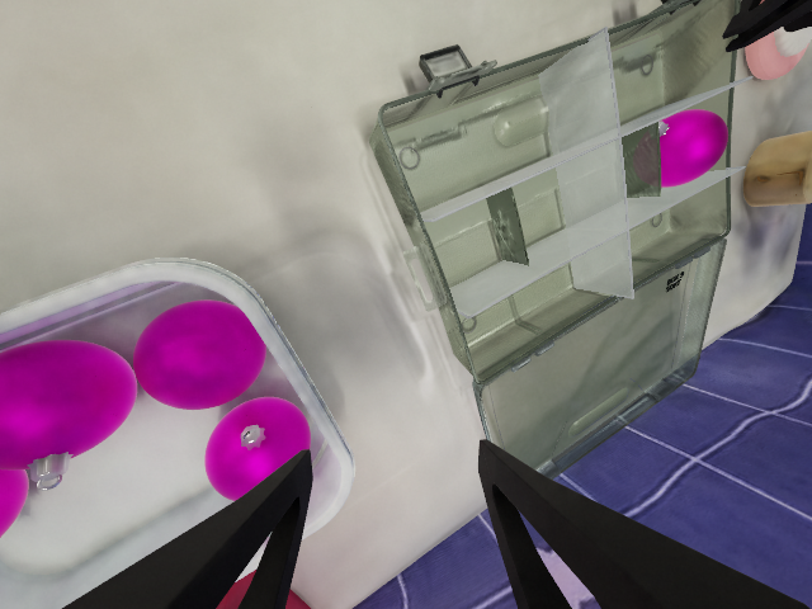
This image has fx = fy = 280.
Q1. Robot self-check: advance 2 centimeters in gripper direction; still short of the magenta ornament ball at x=209, y=338? Reply YES or NO.
A1. YES.

Q2. Please say distance from gripper finger tip until the open storage box at x=594, y=190.
A2. ~23.6 centimeters.

Q3. From the wrist cam's point of view, where is the magenta ornament ball at x=209, y=338 relative to the gripper's aim, horizontally and vertically?
A3. 8.7 centimeters left; 3.5 centimeters up.

Q4. Tell me the end-effector-frame translation to point x=103, y=464.
A4. 18.0 centimeters left; 5.6 centimeters down; 6.9 centimeters forward.

Q5. The gripper must shift which way to line up with point x=5, y=333, left or right?
A5. Left.

Q6. how far to point x=22, y=386 from gripper tips in each direction
A6. 15.2 centimeters left; 2.2 centimeters up; 2.4 centimeters forward.

Q7. How far away does point x=5, y=333 sit from the point where this was shot?
A7. ~10.0 centimeters.

